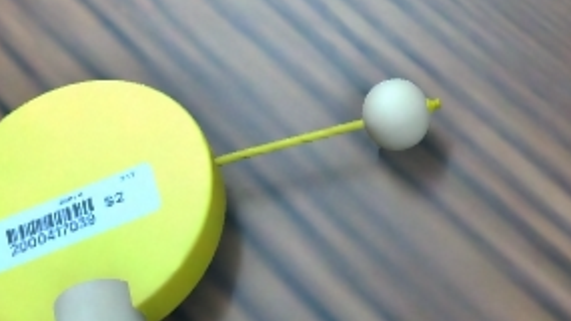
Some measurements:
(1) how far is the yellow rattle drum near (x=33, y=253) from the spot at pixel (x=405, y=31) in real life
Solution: The distance is about 0.077 m.
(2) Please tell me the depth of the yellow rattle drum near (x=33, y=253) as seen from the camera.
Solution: 0.198 m or so.
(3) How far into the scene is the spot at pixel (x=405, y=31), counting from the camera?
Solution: The camera is 0.215 m from the spot at pixel (x=405, y=31).
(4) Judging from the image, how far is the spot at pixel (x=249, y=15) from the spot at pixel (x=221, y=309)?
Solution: That's roughly 0.059 m.
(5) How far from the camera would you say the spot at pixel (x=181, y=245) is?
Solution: 0.192 m or so.
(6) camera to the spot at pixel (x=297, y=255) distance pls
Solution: Somewhere near 0.199 m.
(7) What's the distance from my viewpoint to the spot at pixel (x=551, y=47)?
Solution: 0.206 m from the camera.
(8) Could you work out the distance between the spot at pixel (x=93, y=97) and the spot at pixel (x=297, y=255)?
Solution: Best guess: 0.048 m.
